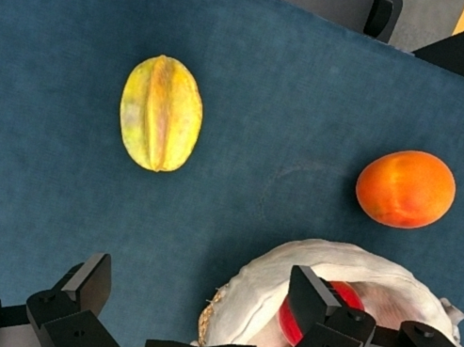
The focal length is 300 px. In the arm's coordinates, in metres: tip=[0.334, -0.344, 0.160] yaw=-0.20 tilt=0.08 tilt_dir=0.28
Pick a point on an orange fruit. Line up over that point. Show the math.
Orange fruit: at (399, 203)
Spot straight below the gripper: (189, 203)
Gap right in the picture ≈ 0.182 m
Gap up in the picture ≈ 0.022 m
Picture right, in the arm's axes = (cos(yaw), sin(yaw)) = (cos(-0.20), sin(-0.20)) = (0.980, -0.199)
Picture up, in the arm's axes = (-sin(yaw), cos(yaw)) = (0.199, 0.980)
Move = gap right * picture right + gap up * picture up = 0.182 * (0.980, -0.199) + 0.022 * (0.199, 0.980) = (0.183, -0.015) m
Target = tip + move = (0.334, -0.344) + (0.183, -0.015) = (0.517, -0.359) m
Distance to move = sqrt(0.183^2 + (-0.015)^2) = 0.184 m
Already lined up (within 0.02 m)? 0.184 >= 0.02, so no
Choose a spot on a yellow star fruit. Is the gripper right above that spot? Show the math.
Yellow star fruit: at (173, 130)
Spot straight below the gripper: (189, 203)
Gap right in the picture ≈ -0.019 m
Gap up in the picture ≈ 0.073 m
Picture right, in the arm's axes = (cos(yaw), sin(yaw)) = (cos(-0.20), sin(-0.20)) = (0.980, -0.199)
Picture up, in the arm's axes = (-sin(yaw), cos(yaw)) = (0.199, 0.980)
Move = gap right * picture right + gap up * picture up = -0.019 * (0.980, -0.199) + 0.073 * (0.199, 0.980) = (-0.004, 0.075) m
Target = tip + move = (0.334, -0.344) + (-0.004, 0.075) = (0.330, -0.269) m
Distance to move = sqrt((-0.004)^2 + 0.075^2) = 0.075 m
Lined up (within 0.02 m)? 0.075 >= 0.02, so no
